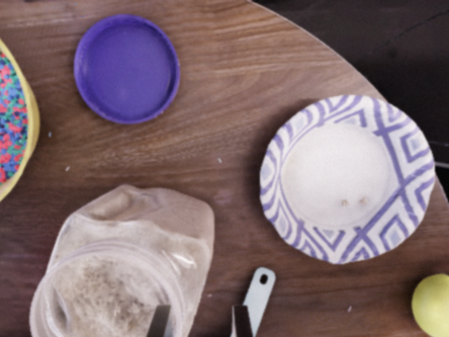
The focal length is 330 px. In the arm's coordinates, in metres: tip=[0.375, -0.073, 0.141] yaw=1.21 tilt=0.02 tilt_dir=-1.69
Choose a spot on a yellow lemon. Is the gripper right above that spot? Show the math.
Yellow lemon: at (440, 298)
Where the gripper would land: (207, 271)
Offset right in the picture ≈ 0.208 m
Offset up in the picture ≈ -0.058 m
Picture right, in the arm's axes = (cos(yaw), sin(yaw)) = (cos(1.21), sin(1.21)) = (0.353, 0.936)
Picture up, in the arm's axes = (-sin(yaw), cos(yaw)) = (-0.936, 0.353)
Move = offset right * picture right + offset up * picture up = 0.208 * (0.353, 0.936) + (-0.058) * (-0.936, 0.353) = (0.128, 0.174) m
Target = tip + move = (0.375, -0.073) + (0.128, 0.174) = (0.503, 0.101) m
Length of the move = sqrt(0.128^2 + 0.174^2) = 0.216 m
Lined up (within 0.02 m)? 0.216 >= 0.02, so no
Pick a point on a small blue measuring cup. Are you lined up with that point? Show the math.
Small blue measuring cup: at (255, 310)
Where the gripper would land: (207, 271)
Offset right in the picture ≈ 0.043 m
Offset up in the picture ≈ -0.084 m
Picture right, in the arm's axes = (cos(yaw), sin(yaw)) = (cos(1.21), sin(1.21)) = (0.353, 0.936)
Picture up, in the arm's axes = (-sin(yaw), cos(yaw)) = (-0.936, 0.353)
Move = offset right * picture right + offset up * picture up = 0.043 * (0.353, 0.936) + (-0.084) * (-0.936, 0.353) = (0.094, 0.011) m
Target = tip + move = (0.375, -0.073) + (0.094, 0.011) = (0.469, -0.062) m
Length of the move = sqrt(0.094^2 + 0.011^2) = 0.095 m
Lined up (within 0.02 m)? 0.095 >= 0.02, so no
